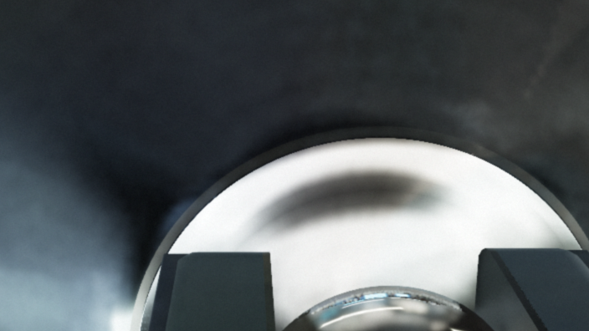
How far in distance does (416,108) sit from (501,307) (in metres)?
0.014

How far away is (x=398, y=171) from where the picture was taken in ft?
0.225

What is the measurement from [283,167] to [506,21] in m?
0.018

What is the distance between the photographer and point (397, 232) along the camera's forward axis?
0.229ft

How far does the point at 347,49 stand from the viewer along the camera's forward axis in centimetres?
6.7

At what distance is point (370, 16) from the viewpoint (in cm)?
6.7

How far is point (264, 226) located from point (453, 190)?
0.013 meters

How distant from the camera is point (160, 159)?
0.069 metres

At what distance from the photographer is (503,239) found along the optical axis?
0.231 feet

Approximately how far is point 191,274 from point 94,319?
0.48 inches

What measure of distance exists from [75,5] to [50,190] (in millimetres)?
13

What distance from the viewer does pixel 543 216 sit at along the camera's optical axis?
0.070 meters

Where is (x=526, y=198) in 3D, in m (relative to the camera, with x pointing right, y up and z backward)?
(0.016, -0.002, -0.070)

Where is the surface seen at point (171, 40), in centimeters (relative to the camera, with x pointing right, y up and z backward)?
(-0.8, 0.9, -6.7)

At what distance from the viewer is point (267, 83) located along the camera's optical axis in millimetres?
67

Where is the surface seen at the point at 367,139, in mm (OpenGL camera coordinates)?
(5, 2, -68)

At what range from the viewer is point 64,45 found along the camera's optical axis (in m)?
0.068
